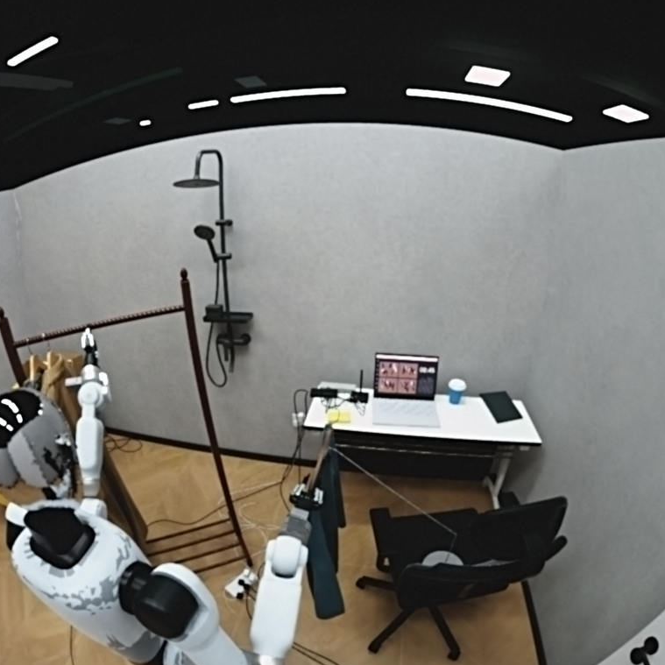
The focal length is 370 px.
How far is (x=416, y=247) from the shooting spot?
1875mm

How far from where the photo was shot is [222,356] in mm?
2294

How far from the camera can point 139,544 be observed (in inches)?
56.25

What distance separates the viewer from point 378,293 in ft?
6.55

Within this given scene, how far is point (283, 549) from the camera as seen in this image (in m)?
0.72

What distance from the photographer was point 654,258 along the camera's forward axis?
907 millimetres

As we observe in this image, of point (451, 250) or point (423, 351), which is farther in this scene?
point (423, 351)

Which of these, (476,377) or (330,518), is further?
(476,377)

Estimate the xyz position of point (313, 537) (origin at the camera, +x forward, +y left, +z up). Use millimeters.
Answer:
(976, 61, -606)

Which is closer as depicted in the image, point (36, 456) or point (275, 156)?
point (36, 456)

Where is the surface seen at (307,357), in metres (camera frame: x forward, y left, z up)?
(2.206, 0.152, -0.152)

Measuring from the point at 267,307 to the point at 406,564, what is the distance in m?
1.54

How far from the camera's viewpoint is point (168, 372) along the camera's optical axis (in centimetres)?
241.6

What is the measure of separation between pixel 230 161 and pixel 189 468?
6.814 feet

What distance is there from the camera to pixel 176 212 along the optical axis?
6.543 feet

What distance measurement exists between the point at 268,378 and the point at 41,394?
187.9cm

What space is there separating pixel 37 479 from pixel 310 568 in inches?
40.28
